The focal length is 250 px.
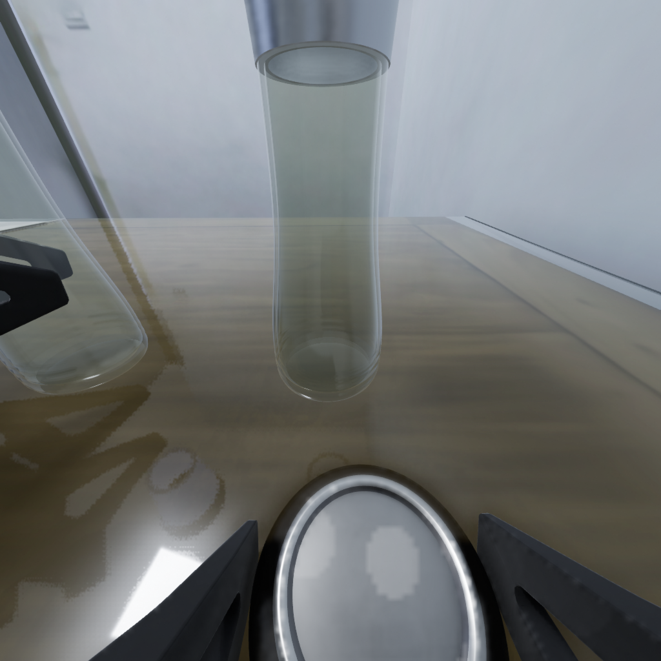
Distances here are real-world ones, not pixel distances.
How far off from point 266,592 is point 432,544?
0.147 feet

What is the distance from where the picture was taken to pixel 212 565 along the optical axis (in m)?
0.052

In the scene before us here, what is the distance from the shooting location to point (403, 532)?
6.9cm

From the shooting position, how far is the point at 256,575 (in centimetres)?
6.5

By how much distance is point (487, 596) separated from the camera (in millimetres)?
60

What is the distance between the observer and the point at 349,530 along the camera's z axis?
7.0cm

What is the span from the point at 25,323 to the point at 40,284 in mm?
18

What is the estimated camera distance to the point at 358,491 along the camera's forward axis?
0.078m

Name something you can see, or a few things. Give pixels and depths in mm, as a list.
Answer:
- glass container (337, 143): 70 mm

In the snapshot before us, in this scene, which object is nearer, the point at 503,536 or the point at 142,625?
the point at 142,625

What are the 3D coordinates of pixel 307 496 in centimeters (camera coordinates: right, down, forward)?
(-0.7, 5.2, 7.7)

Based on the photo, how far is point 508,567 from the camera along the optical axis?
60 mm

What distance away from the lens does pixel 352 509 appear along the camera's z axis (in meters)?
0.074

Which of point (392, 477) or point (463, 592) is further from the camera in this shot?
point (392, 477)

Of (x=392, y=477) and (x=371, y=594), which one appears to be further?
(x=392, y=477)

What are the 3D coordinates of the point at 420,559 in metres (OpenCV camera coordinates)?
(0.024, 0.060, 0.065)

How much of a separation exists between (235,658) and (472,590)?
57 mm

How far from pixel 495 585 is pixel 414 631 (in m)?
0.027
